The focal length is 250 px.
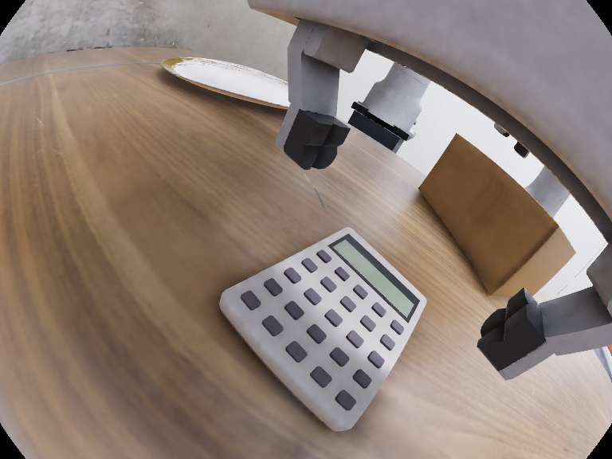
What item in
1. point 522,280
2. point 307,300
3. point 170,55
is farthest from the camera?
point 170,55

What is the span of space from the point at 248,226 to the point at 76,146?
12.2 cm

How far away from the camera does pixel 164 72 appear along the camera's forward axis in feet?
0.861

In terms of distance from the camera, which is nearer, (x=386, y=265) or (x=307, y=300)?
(x=307, y=300)

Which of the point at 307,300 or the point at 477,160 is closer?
the point at 307,300

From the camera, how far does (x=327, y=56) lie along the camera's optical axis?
0.212 ft

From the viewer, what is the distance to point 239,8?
1.671 ft

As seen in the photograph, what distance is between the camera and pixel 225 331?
73 mm

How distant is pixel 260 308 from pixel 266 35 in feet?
3.014

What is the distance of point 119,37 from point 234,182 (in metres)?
0.582

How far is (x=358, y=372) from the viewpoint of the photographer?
2.71 inches

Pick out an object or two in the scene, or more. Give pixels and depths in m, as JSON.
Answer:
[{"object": "light grey calculator", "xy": [316, 298], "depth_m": 0.085}, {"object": "white plate", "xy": [218, 72], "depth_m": 0.336}, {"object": "brown cardboard packing box", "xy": [487, 221], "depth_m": 0.182}]

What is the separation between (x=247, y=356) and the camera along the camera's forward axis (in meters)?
0.070

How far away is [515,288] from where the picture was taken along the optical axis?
172mm

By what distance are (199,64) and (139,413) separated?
45.7 cm

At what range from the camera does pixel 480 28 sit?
0.027 m

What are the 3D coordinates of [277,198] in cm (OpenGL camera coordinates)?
(-1.6, 1.7, -14.0)

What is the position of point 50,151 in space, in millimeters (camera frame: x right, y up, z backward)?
(-149, 45, -85)
